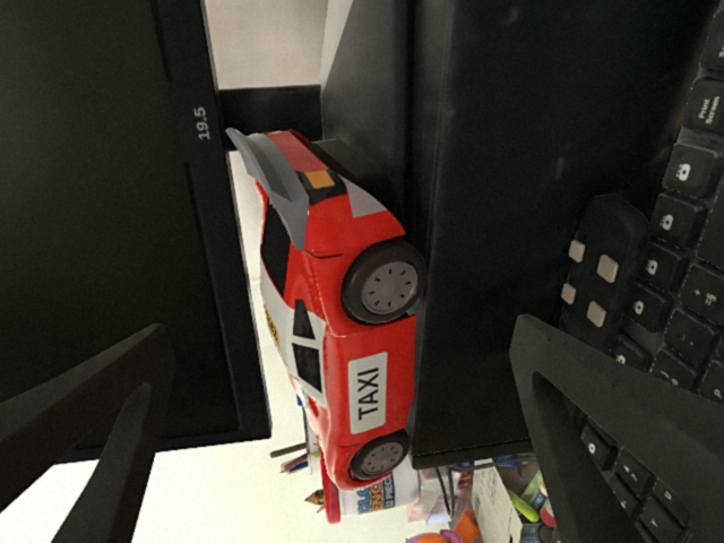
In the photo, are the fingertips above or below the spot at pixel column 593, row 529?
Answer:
In the photo, the fingertips are above the spot at pixel column 593, row 529.
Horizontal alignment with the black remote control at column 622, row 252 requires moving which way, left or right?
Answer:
right
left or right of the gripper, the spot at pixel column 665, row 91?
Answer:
Going by the photo, right.
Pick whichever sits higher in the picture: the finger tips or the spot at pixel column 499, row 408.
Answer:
In the picture, the finger tips appear higher than the spot at pixel column 499, row 408.
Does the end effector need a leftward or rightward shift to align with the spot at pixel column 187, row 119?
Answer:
Left, that's it.
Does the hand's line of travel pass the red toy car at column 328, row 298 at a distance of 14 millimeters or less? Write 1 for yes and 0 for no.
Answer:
0
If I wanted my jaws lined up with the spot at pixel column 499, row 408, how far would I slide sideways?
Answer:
Close to 88 millimeters right.
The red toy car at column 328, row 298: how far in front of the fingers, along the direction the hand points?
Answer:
Approx. 62 millimeters.
